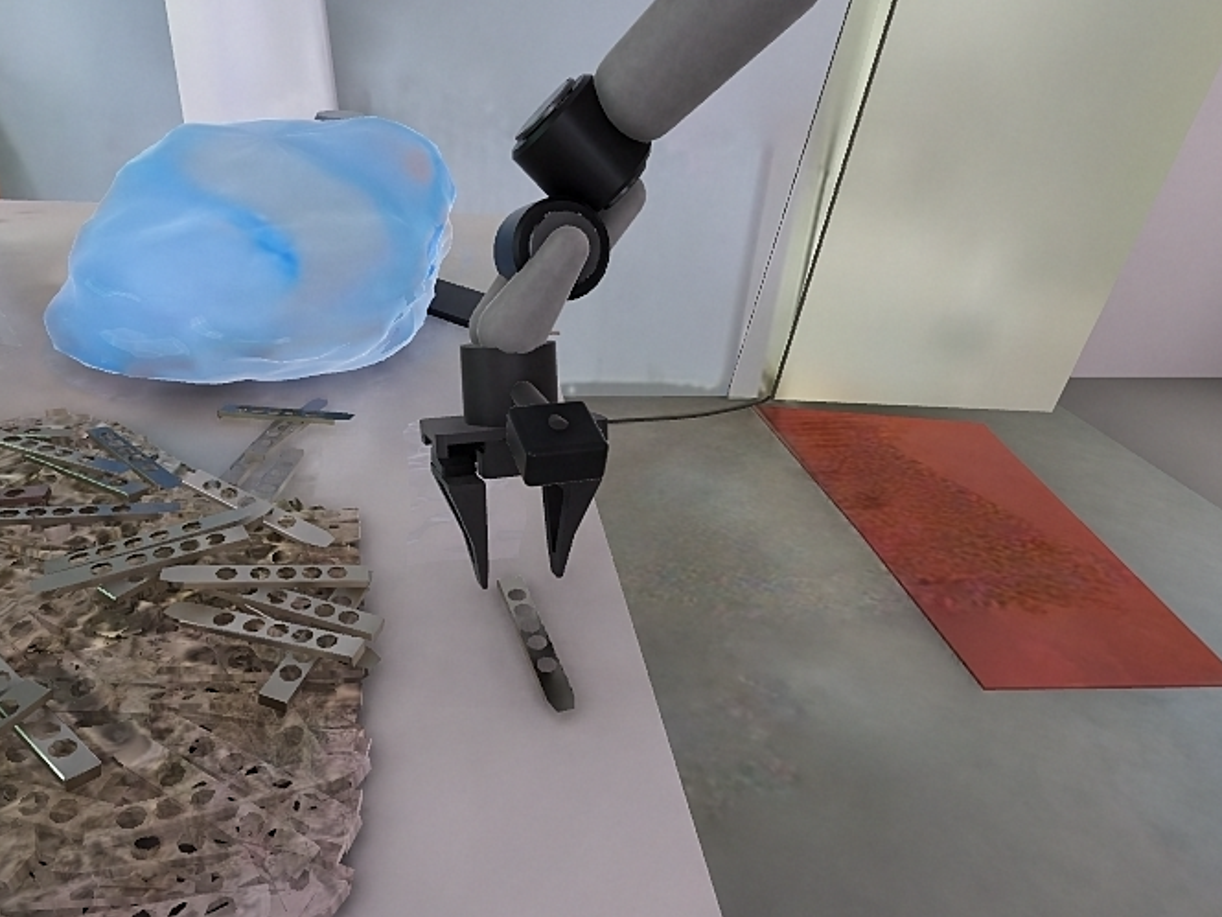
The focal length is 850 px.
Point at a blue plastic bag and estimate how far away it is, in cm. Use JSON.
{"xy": [299, 207], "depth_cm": 77.1}
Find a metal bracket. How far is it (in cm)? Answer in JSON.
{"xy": [553, 680], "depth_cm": 48.3}
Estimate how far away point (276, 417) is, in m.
0.719
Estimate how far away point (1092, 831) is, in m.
1.347
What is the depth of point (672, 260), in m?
2.389
